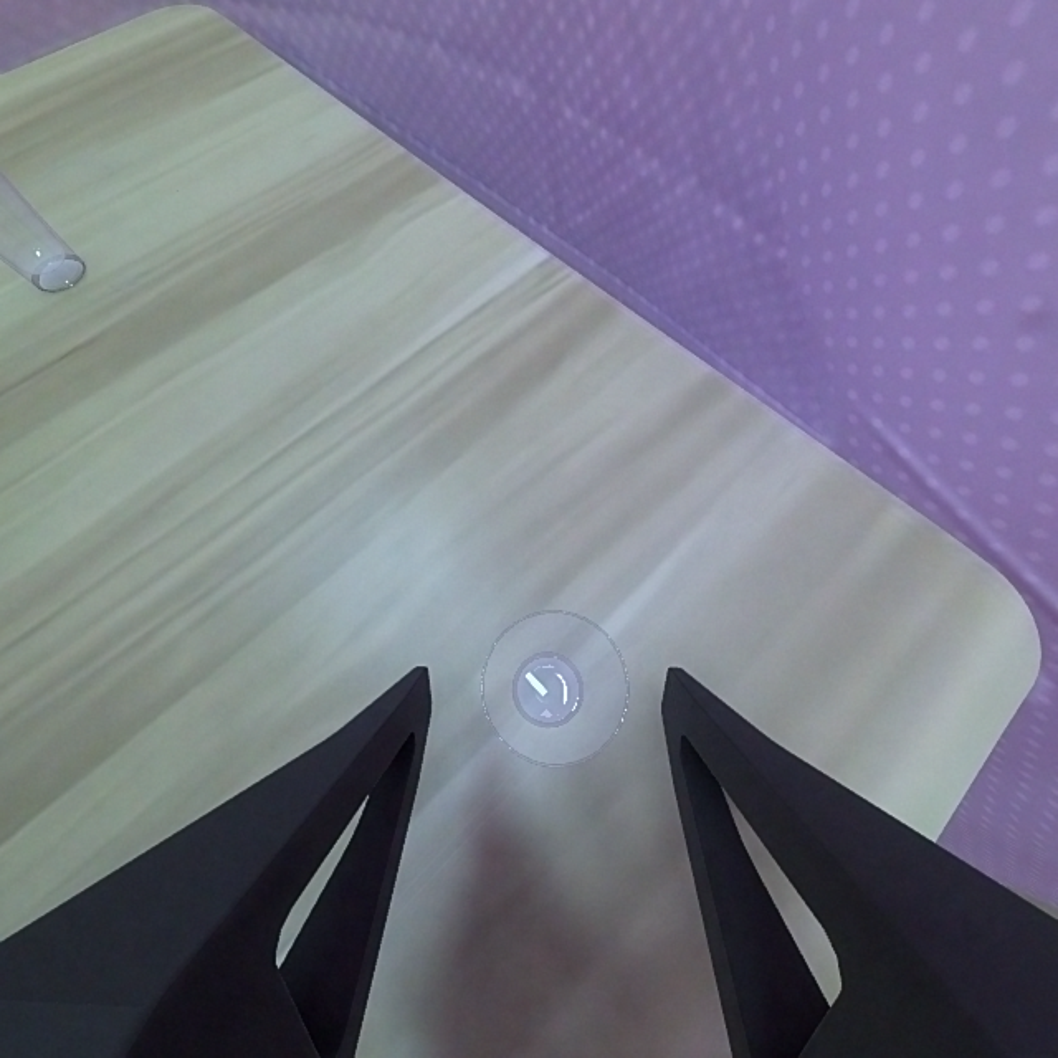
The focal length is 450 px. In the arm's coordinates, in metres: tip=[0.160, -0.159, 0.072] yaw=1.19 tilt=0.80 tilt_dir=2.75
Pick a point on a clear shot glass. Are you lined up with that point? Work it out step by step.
Clear shot glass: at (574, 716)
Where the gripper would land if it went straight down: (542, 689)
Gap right in the picture ≈ 0.009 m
Gap up in the picture ≈ -0.007 m
Picture right, in the arm's axes = (cos(yaw), sin(yaw)) = (cos(1.19), sin(1.19)) = (0.372, 0.928)
Picture up, in the arm's axes = (-sin(yaw), cos(yaw)) = (-0.928, 0.372)
Move = gap right × picture right + gap up × picture up = 0.009 × (0.372, 0.928) + (-0.007) × (-0.928, 0.372) = (0.010, 0.006) m
New position = tip + move = (0.160, -0.159) + (0.010, 0.006) = (0.170, -0.153) m
Distance to move = √(0.010² + 0.006²) = 0.012 m
Lined up (within 0.02 m)? 0.012 < 0.02, so yes
